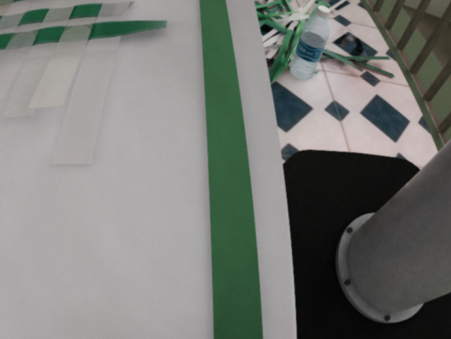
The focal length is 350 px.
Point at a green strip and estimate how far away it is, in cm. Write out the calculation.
Location: (224, 180)
Opposite edges: (208, 188), (251, 186)
Apparent span = √((251 − 208)² + (188 − 186)²) = 43 px
True span ≈ 1.8 cm
Depth = focal length × true span ÷ apparent span = 350 × 1.8 ÷ 43 = 14.7 cm
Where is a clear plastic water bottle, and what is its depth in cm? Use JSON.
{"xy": [310, 35], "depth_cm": 70.5}
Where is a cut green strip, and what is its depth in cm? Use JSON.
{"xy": [280, 59], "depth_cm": 82.8}
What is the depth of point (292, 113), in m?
0.783
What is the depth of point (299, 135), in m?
0.756
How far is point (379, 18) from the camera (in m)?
1.019
